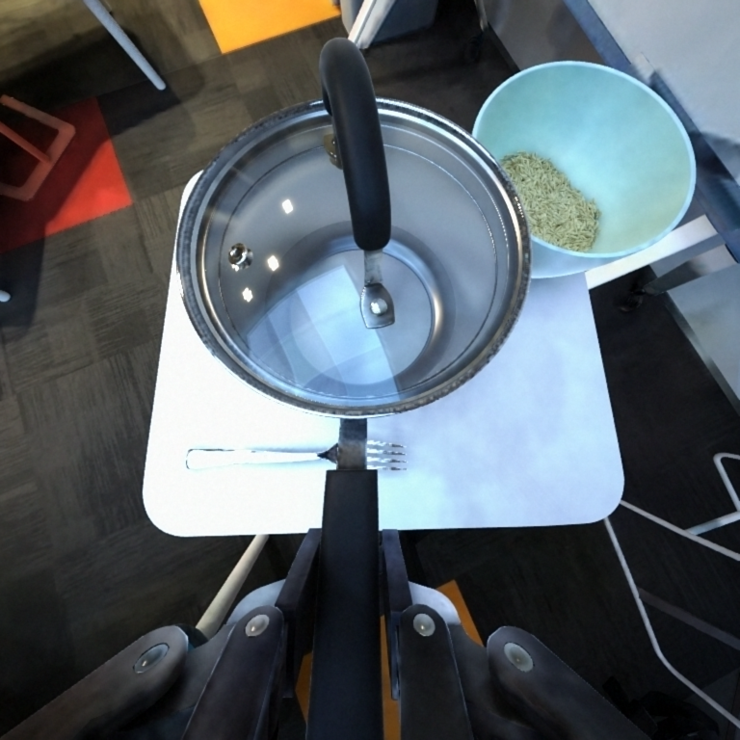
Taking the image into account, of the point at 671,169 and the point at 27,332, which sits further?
the point at 27,332

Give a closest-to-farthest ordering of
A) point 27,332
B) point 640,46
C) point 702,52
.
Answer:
point 702,52
point 640,46
point 27,332

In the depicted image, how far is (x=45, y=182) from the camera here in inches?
36.74

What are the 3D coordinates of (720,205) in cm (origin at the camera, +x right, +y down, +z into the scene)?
(64.4, -30.2, 40.2)

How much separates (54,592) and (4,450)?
523 mm

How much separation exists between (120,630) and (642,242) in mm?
1474

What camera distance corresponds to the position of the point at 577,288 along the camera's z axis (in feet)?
0.704

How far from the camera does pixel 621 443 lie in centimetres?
80.3

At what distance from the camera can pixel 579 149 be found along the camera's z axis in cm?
18.8

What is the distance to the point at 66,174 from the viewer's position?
939mm

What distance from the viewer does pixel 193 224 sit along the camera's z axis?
112mm

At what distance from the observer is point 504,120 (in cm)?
17.5

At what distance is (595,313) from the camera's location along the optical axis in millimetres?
871

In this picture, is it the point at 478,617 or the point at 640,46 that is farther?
the point at 478,617

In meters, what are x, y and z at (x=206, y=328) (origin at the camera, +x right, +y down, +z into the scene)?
(-0.078, -0.020, 0.105)

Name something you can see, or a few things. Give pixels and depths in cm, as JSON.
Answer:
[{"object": "silver pot", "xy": [346, 558], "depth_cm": 7.8}, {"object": "glass pot lid", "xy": [374, 225], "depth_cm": 6.3}, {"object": "light blue bowl", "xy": [604, 140], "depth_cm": 17.8}, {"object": "fork", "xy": [230, 457], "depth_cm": 18.9}]

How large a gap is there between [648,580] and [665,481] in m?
0.337

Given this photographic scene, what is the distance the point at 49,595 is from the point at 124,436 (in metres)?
0.539
